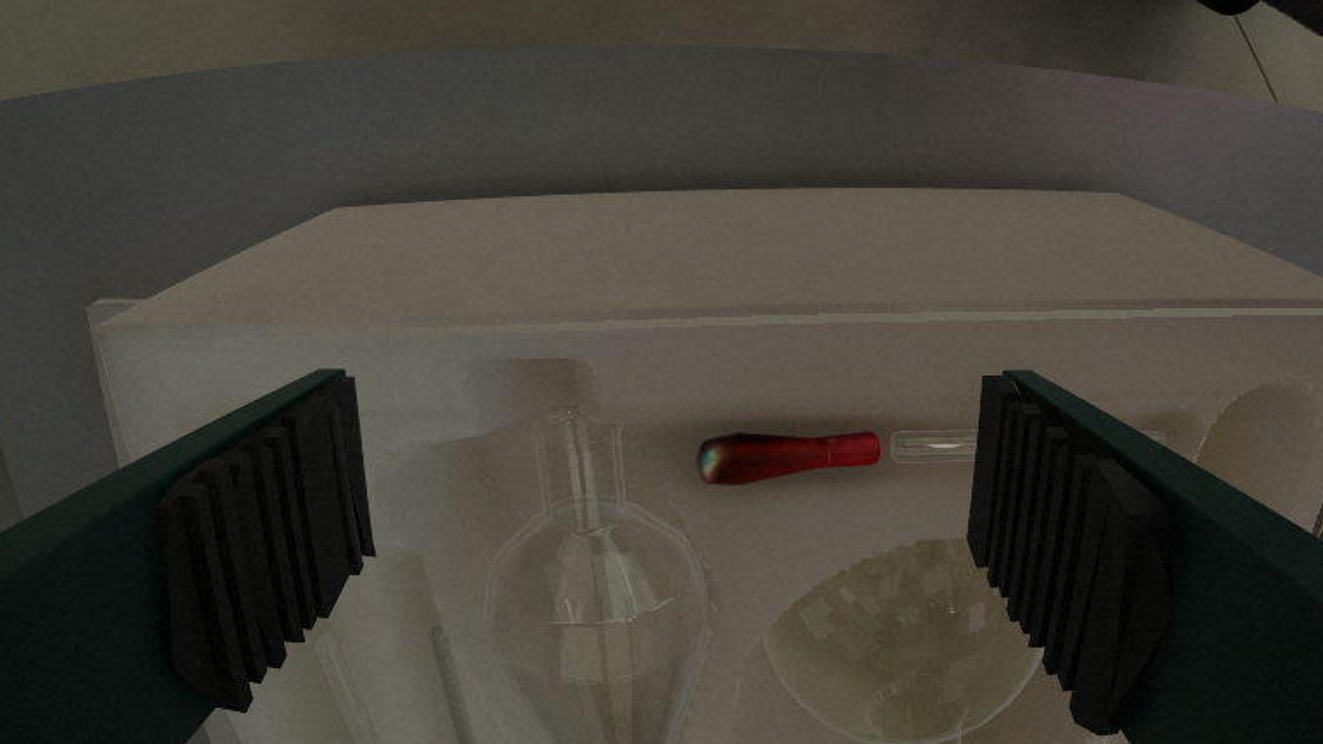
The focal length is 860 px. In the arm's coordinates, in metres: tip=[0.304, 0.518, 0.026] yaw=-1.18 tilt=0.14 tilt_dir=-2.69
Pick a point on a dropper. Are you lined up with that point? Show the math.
Dropper: pixel (931, 450)
Where the gripper would land: (679, 310)
Gap right in the picture ≈ 0.054 m
Gap up in the picture ≈ -0.031 m
Picture right, in the arm's axes = (cos(yaw), sin(yaw)) = (cos(-1.18), sin(-1.18)) = (0.381, -0.925)
Picture up, in the arm's axes = (-sin(yaw), cos(yaw)) = (0.925, 0.381)
Move = gap right × picture right + gap up × picture up = 0.054 × (0.381, -0.925) + (-0.031) × (0.925, 0.381) = (-0.008, -0.062) m
Goal = tip + move = (0.304, 0.518) + (-0.008, -0.062) = (0.296, 0.456) m
Distance to move = √((-0.008)² + (-0.062)²) = 0.063 m
Lined up (within 0.02 m)? 0.063 ≥ 0.02, so no
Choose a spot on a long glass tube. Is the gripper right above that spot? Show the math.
Long glass tube: pixel (445, 669)
Where the gripper would land: (679, 310)
Gap right in the picture ≈ -0.060 m
Gap up in the picture ≈ -0.093 m
Picture right, in the arm's axes = (cos(yaw), sin(yaw)) = (cos(-1.18), sin(-1.18)) = (0.381, -0.925)
Picture up, in the arm's axes = (-sin(yaw), cos(yaw)) = (0.925, 0.381)
Move = gap right × picture right + gap up × picture up = -0.060 × (0.381, -0.925) + (-0.093) × (0.925, 0.381) = (-0.109, 0.020) m
Goal = tip + move = (0.304, 0.518) + (-0.109, 0.020) = (0.195, 0.538) m
Distance to move = √((-0.109)² + 0.020²) = 0.111 m
Lined up (within 0.02 m)? 0.111 ≥ 0.02, so no
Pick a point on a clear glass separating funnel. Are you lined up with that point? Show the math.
Clear glass separating funnel: pixel (583, 598)
Where the gripper would land: (679, 310)
Gap right in the picture ≈ -0.021 m
Gap up in the picture ≈ -0.059 m
Picture right, in the arm's axes = (cos(yaw), sin(yaw)) = (cos(-1.18), sin(-1.18)) = (0.381, -0.925)
Picture up, in the arm's axes = (-sin(yaw), cos(yaw)) = (0.925, 0.381)
Move = gap right × picture right + gap up × picture up = -0.021 × (0.381, -0.925) + (-0.059) × (0.925, 0.381) = (-0.063, -0.003) m
Goal = tip + move = (0.304, 0.518) + (-0.063, -0.003) = (0.241, 0.515) m
Distance to move = √((-0.063)² + (-0.003)²) = 0.063 m
Lined up (within 0.02 m)? 0.063 ≥ 0.02, so no
